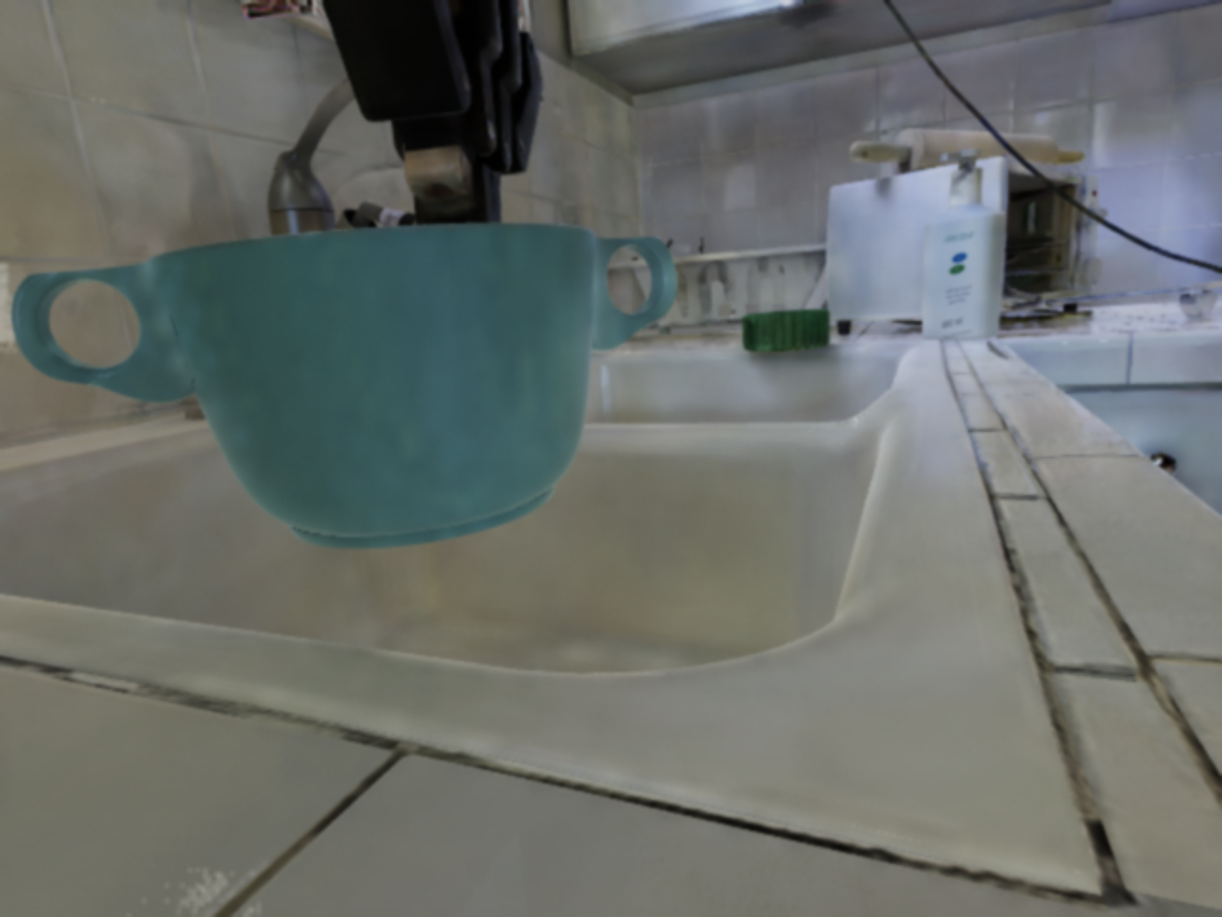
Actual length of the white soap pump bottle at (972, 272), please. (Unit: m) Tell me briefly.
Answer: Best guess, 0.142 m.
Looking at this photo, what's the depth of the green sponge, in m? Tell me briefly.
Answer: Looks like 0.825 m.
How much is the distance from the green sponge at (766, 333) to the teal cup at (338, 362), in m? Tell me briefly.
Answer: Just about 0.742 m.
